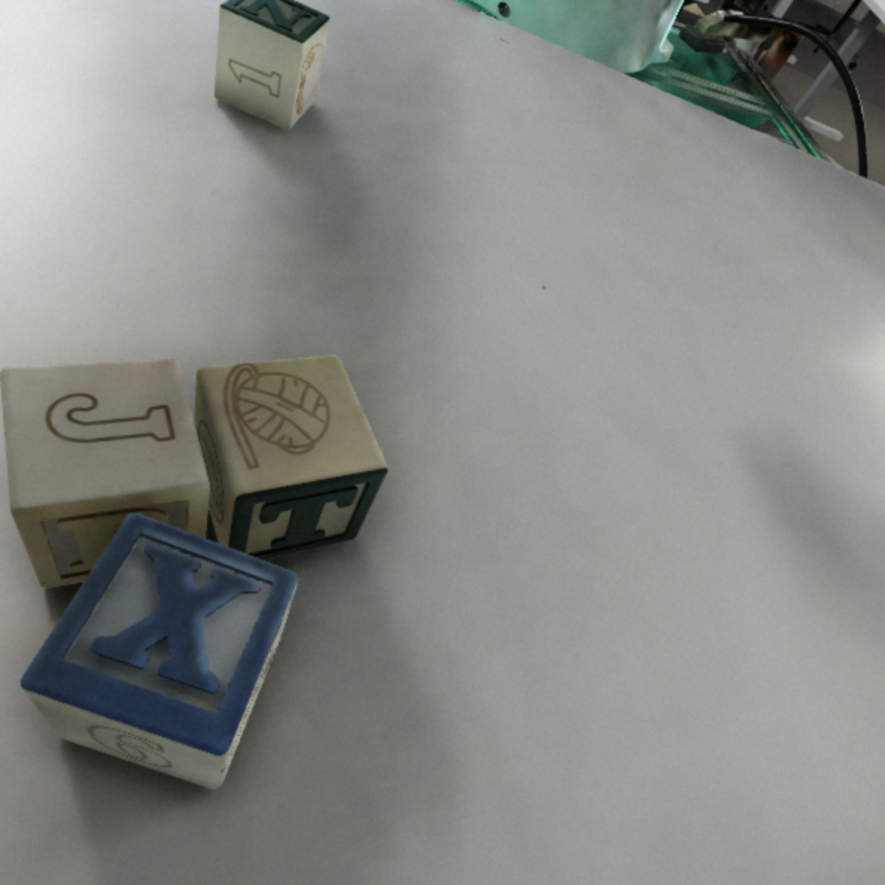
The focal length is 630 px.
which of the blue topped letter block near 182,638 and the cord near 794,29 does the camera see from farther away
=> The cord
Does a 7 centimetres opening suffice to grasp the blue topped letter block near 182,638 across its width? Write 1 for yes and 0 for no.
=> 1
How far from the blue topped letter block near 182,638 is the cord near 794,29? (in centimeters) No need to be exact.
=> 68 centimetres
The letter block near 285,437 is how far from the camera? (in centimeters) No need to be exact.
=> 12 centimetres
